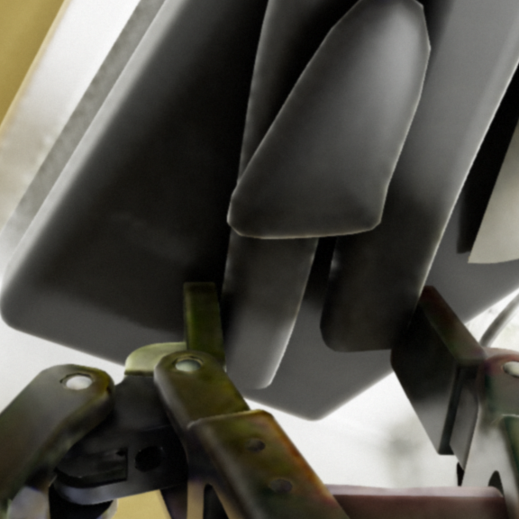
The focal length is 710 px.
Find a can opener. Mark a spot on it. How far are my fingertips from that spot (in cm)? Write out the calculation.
Where the fingertips would meet: at (303, 316), depth ≈ 17.1 cm
Can opener: at (405, 82), depth ≈ 10.0 cm
Ahead = object depth − fingertip depth = 10.0 − 17.1 = -7.1 cm
Right of the fingertips ≈ 0.2 cm
Down from the fingertips ≈ -3.4 cm
Total distance = √(ahead² + right² + down²) = √((-7.1)² + 0.2² + (-3.4)²) = 7.9 cm
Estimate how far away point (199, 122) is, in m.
0.13
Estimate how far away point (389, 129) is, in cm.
10.6
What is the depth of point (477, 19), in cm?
10.1
